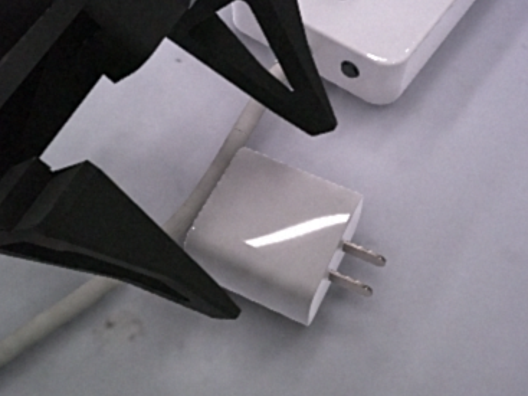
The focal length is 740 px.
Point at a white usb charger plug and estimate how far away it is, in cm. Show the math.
Pixel: (307, 231)
Edges: (261, 303), (320, 177)
Apparent size = sqrt((320 - 261)^2 + (303 - 177)^2) = 139 px
True size: about 4.9 cm
Depth = focal length * true size / apparent size = 740 * 4.9 / 139 = 26.1 cm
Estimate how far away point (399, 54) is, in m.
0.289
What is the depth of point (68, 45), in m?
0.230
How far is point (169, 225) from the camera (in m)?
0.277
